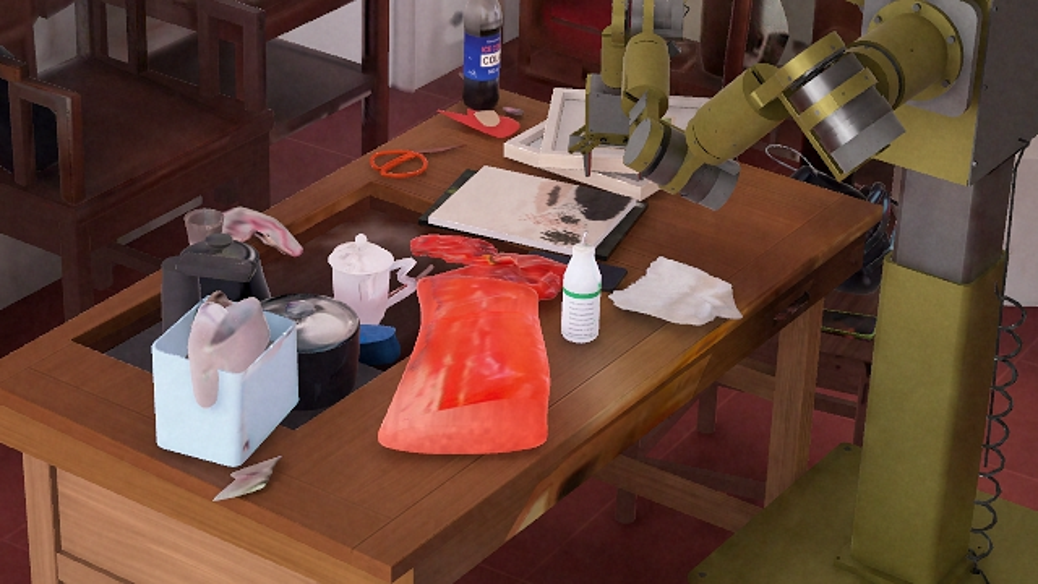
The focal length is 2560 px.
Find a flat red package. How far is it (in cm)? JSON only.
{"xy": [495, 344], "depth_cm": 345.5}
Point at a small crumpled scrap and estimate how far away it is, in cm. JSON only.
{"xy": [260, 471], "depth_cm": 323.0}
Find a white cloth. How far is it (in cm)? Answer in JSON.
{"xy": [673, 279], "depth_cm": 371.4}
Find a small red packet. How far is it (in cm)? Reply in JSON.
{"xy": [505, 128], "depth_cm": 418.7}
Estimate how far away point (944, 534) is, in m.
3.820
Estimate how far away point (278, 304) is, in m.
3.514
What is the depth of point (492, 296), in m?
3.582
